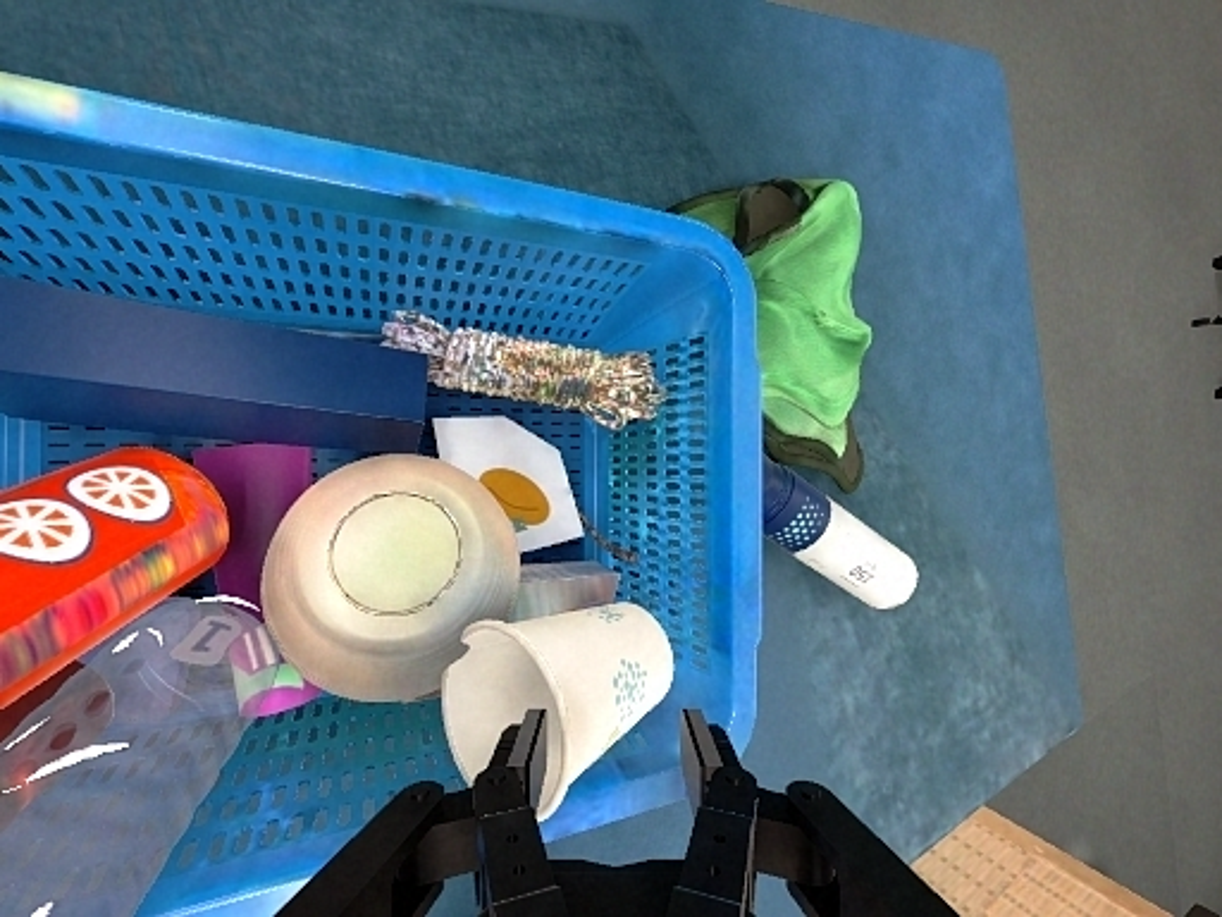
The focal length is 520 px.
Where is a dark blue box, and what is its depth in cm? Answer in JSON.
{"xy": [266, 388], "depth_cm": 20.9}
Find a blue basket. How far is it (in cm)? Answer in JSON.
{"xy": [683, 280], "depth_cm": 25.8}
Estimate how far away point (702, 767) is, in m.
0.146
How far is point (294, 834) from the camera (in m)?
0.264
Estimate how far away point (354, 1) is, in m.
0.281
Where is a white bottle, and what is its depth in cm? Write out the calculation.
Location: (877, 567)
Endpoints: (821, 574), (858, 518)
Apparent size = √((858 - 821)² + (574 - 518)²) = 67 px
Real size ≈ 4.8 cm
Depth = focal length · real size / apparent size = 520 · 4.8 / 67 = 37.3 cm
